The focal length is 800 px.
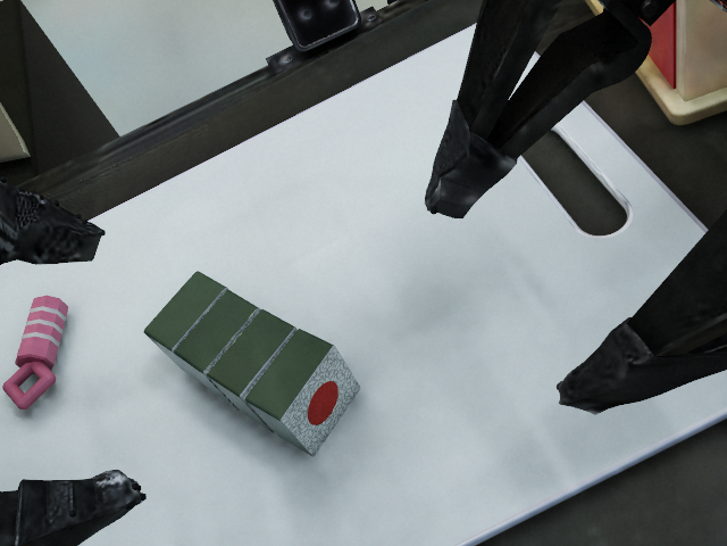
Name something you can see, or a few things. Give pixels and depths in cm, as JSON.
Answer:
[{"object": "pink striped cylinder", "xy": [46, 345], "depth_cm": 40.7}, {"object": "dark green block", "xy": [195, 347], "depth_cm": 34.6}]

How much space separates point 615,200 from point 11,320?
1.073 ft

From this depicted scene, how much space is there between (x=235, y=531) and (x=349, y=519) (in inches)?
1.93

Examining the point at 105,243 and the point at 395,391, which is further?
the point at 105,243

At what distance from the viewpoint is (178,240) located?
44.4 centimetres

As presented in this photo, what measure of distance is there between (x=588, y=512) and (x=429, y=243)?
14.7 cm

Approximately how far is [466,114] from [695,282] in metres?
0.088

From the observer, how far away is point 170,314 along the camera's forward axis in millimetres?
361

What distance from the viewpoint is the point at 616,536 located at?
11.48 inches

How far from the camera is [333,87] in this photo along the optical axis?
0.494 m

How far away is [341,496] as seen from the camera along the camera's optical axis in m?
0.326

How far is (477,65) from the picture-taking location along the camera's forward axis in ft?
0.735

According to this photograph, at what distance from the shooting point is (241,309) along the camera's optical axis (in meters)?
0.350

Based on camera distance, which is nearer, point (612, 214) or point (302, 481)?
point (302, 481)

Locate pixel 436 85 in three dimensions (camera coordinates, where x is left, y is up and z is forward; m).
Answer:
(-0.042, 0.106, 0.456)

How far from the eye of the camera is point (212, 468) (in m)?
0.352

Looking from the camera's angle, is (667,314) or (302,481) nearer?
(667,314)

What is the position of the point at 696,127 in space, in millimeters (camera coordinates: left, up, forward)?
(-163, 71, 392)
